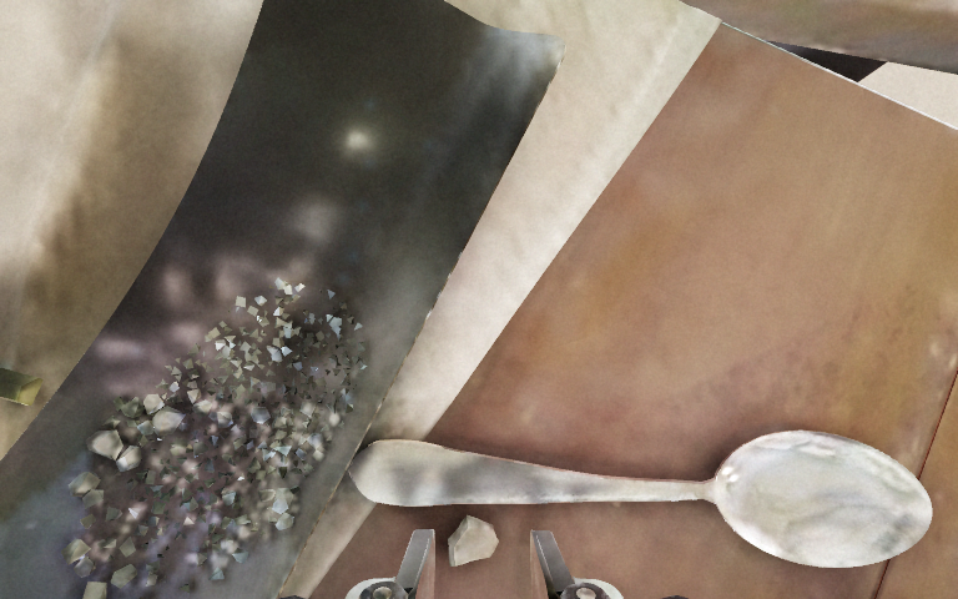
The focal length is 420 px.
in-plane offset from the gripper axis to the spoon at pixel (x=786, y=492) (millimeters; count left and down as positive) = [-114, -17]
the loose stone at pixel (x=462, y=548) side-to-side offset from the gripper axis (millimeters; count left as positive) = 7
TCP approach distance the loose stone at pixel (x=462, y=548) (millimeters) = 6
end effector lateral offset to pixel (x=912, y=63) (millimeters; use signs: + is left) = -283
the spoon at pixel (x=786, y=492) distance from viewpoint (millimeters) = 157
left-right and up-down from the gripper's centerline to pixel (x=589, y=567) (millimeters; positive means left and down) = [-40, 10]
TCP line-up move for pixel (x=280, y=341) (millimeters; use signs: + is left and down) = [75, -73]
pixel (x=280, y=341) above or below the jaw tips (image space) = above
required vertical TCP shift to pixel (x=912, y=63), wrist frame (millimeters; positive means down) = -256
